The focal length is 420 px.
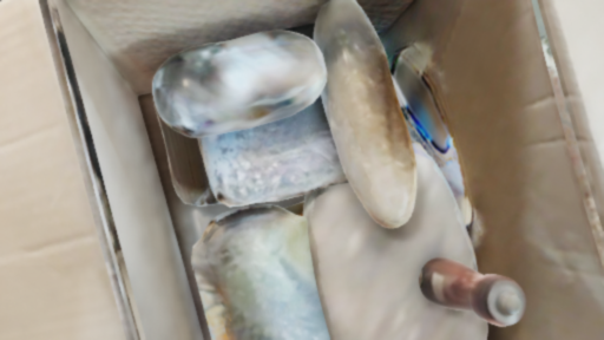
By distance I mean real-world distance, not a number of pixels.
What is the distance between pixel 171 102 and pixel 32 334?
18.9 centimetres

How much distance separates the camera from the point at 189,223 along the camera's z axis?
526 millimetres

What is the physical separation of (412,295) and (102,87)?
0.350m

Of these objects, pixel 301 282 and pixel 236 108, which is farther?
pixel 301 282

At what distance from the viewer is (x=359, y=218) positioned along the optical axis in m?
0.436

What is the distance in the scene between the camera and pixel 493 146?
38.2 cm

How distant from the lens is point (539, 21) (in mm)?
1132

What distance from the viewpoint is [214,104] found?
34.6cm

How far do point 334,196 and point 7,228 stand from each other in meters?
0.283

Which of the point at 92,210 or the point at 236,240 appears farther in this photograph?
the point at 236,240

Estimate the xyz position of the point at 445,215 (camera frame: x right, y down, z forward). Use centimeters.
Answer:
(15.5, 4.9, 45.2)

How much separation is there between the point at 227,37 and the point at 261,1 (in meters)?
0.071

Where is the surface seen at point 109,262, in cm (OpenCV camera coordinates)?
(-10.7, 5.1, 23.2)

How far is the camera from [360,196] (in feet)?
1.320

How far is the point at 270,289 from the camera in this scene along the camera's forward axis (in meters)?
0.438

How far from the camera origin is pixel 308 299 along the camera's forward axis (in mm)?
448

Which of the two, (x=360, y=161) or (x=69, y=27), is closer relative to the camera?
(x=69, y=27)
